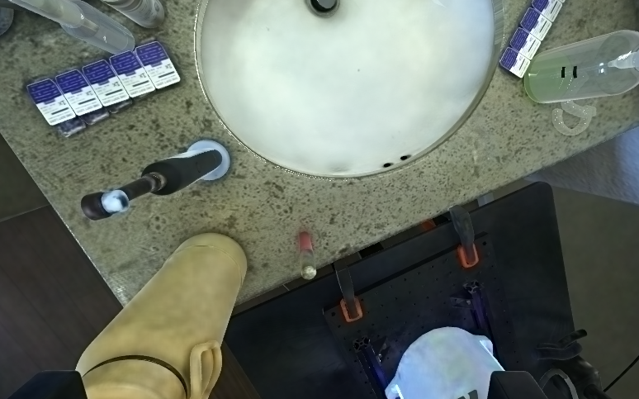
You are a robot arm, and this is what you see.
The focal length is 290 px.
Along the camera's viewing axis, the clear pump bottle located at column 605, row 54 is 28.4 cm out.
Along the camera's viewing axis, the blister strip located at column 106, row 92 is 35.3 cm out.
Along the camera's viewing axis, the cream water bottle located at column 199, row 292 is 28.5 cm out.
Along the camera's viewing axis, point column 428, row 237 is 45.8 cm out.
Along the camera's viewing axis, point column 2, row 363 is 132.2 cm out.
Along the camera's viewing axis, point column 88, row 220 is 40.1 cm out.
